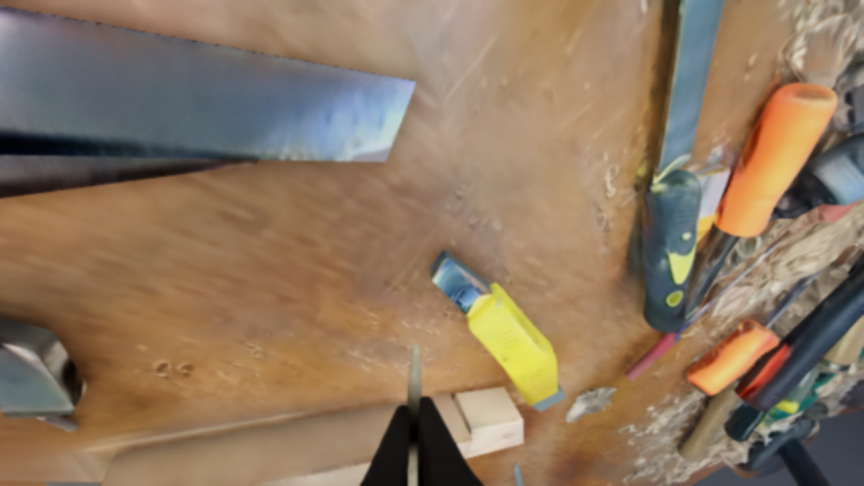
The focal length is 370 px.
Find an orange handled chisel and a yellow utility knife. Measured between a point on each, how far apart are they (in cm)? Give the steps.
Orange handled chisel: pixel (741, 213), depth ~ 21.3 cm
Yellow utility knife: pixel (506, 331), depth ~ 21.6 cm
Gap in the image plane ~ 15.2 cm
Depth gap = 21.6 - 21.3 = 0.3 cm
Distance = sqrt(gap in the image plane**2 + depth gap**2) = sqrt(15.2**2 + 0.3**2) = 15.2 cm
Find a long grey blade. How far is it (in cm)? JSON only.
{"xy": [168, 99], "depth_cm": 11.6}
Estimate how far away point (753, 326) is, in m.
0.32
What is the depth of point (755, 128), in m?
0.20
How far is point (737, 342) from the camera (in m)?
0.33
